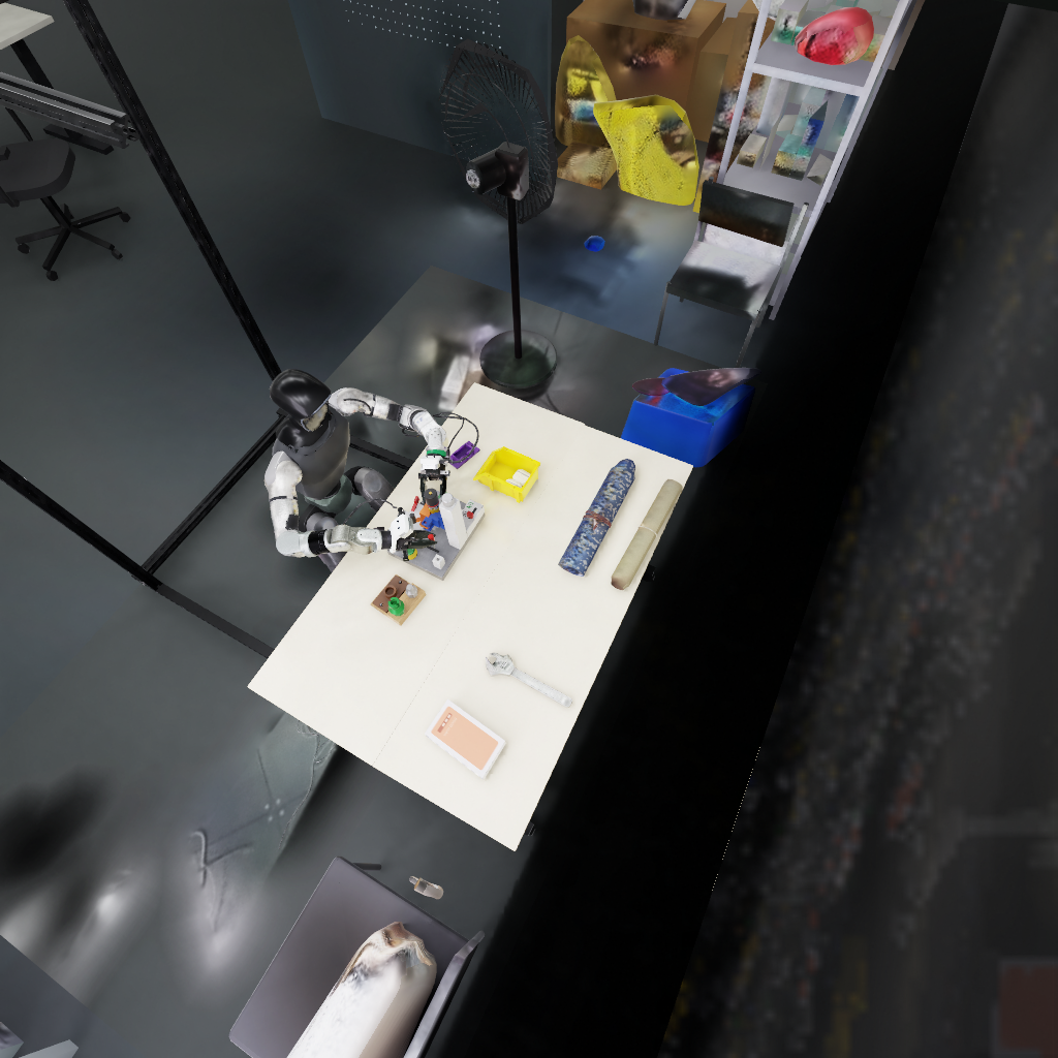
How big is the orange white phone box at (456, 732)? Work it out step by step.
Physical size ≈ 18.3 cm
Edge pixels: (435, 717), (494, 760)
Size in pixels = sqrt((494 - 435)^2 + (760 - 717)^2) = 73 px
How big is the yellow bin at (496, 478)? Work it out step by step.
Physical size ≈ 17.2 cm
Edge pixels: (484, 461), (533, 484)
Size in pixels = sqrt((533 - 484)^2 + (484 - 461)^2) = 54 px
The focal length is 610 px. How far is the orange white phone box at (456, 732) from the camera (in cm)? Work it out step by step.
Distance = focal length * physical size / size in pixels = 610 * 18.3 / 73 = 152.9 cm
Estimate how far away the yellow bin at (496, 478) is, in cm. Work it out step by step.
Distance = focal length * physical size / size in pixels = 610 * 17.2 / 54 = 194.3 cm
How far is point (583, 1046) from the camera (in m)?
1.807
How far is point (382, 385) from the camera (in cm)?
309.0
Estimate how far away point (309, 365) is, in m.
3.170
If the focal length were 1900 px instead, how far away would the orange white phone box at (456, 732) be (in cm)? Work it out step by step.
Distance = focal length * physical size / size in pixels = 1900 * 18.3 / 73 = 476.3 cm
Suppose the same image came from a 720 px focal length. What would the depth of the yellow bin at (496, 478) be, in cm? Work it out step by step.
Distance = focal length * physical size / size in pixels = 720 * 17.2 / 54 = 229.3 cm
